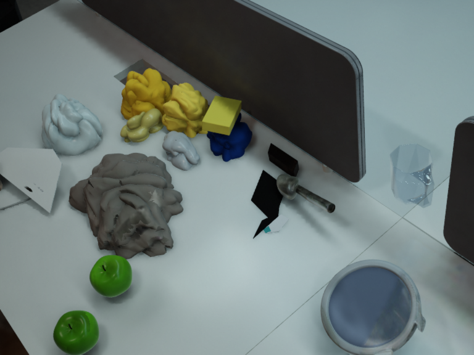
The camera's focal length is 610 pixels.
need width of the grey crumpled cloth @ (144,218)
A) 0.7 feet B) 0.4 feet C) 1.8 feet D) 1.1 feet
A
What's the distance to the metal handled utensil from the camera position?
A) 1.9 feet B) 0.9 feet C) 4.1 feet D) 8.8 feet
C
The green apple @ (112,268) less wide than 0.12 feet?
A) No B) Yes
A
